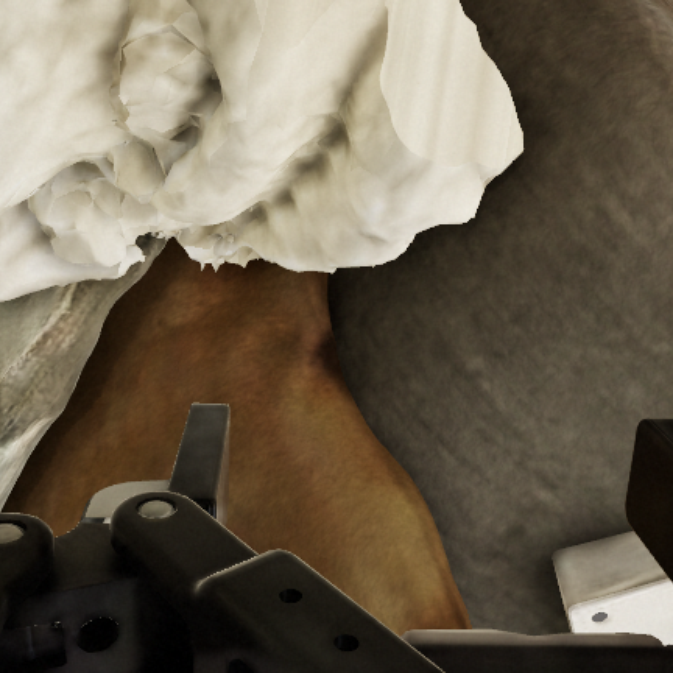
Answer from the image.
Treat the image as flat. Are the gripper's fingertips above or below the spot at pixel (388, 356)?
below
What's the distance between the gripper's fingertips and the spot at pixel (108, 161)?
11.1 centimetres
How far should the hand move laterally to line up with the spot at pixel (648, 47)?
6.7 centimetres to the right
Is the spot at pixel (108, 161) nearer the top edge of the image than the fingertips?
yes
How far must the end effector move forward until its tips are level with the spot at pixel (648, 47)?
7.2 centimetres
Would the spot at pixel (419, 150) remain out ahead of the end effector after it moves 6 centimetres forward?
no
